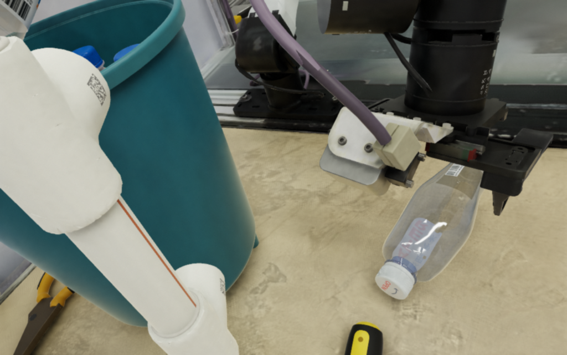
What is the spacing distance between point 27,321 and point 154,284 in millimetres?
388

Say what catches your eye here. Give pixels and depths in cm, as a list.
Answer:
- clear plastic bottle (441, 219): 35.2 cm

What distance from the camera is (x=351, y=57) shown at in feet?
2.357

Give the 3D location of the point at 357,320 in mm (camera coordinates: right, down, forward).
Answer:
(71, 135, 361)

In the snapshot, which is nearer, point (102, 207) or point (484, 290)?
point (102, 207)

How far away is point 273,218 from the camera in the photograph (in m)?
0.485

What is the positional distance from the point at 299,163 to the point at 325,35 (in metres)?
0.402

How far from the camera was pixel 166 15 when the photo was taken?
0.350 metres

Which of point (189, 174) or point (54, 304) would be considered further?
point (54, 304)

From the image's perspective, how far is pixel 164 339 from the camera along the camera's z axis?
19.9 cm

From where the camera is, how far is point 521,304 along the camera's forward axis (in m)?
0.332

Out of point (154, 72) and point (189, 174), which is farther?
point (189, 174)

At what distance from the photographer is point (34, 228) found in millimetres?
263

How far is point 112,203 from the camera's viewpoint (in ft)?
0.472

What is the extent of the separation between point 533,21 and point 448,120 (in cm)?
53.9

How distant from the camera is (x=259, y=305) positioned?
15.75 inches

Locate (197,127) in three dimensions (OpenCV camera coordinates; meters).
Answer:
(-0.070, -0.041, 0.308)

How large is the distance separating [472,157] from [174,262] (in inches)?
9.78
